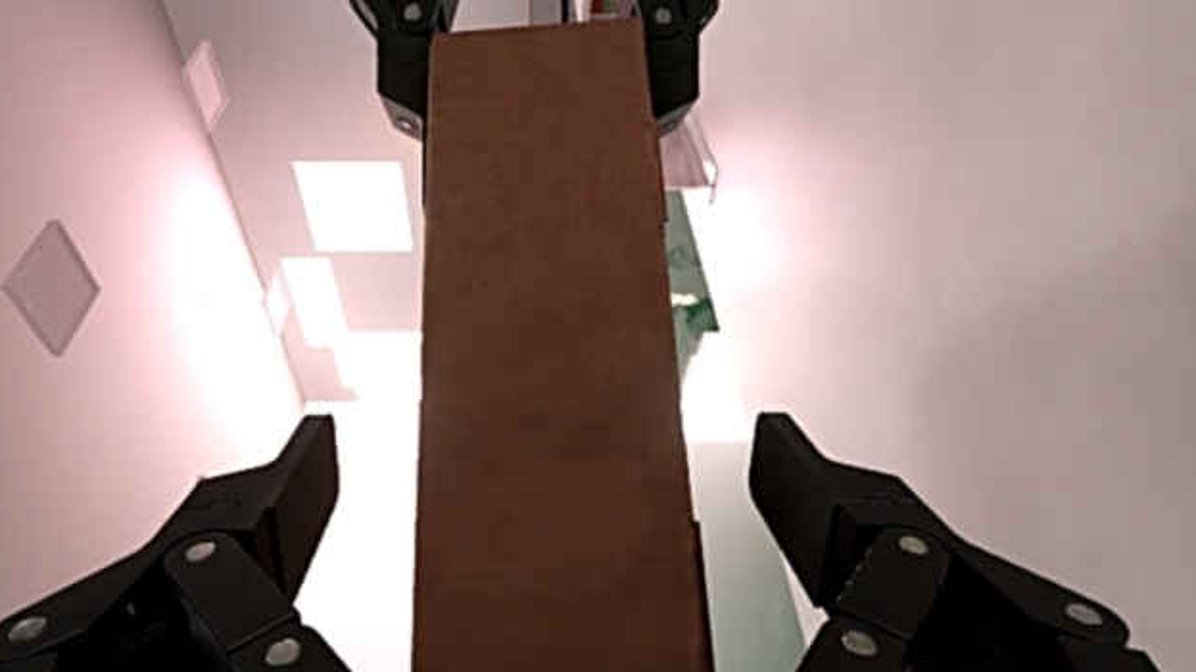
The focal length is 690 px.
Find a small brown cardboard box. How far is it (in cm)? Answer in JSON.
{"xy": [582, 548], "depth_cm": 12.5}
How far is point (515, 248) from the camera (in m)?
0.146
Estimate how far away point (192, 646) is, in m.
0.100
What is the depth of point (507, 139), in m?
0.155
